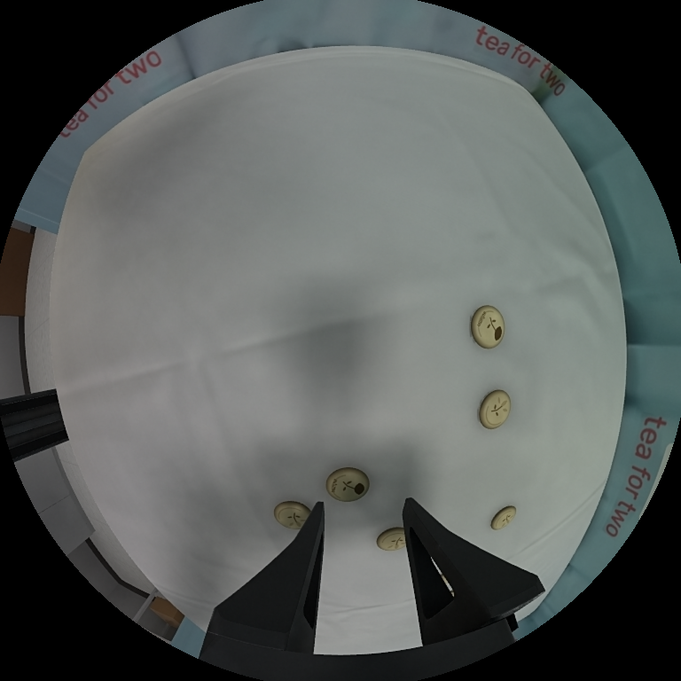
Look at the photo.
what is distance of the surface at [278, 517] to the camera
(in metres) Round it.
Roughly 0.12 m from the viewpoint.
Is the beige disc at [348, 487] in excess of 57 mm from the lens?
Yes
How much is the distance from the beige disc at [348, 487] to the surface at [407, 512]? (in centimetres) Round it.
They're about 4 cm apart.
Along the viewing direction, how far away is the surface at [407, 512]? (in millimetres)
Looks like 90 mm.
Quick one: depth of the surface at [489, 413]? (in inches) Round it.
About 5 in from the camera.
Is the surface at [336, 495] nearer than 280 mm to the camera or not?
Yes
